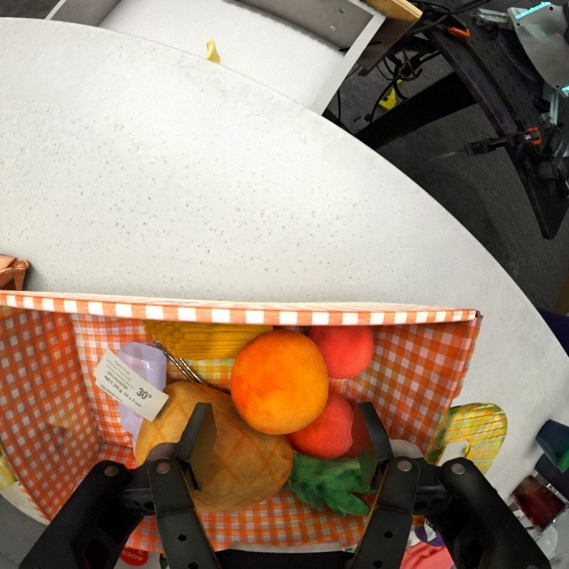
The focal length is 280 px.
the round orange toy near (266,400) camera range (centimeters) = 12.5
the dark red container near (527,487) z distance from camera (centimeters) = 35.2
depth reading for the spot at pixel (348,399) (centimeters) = 20.3
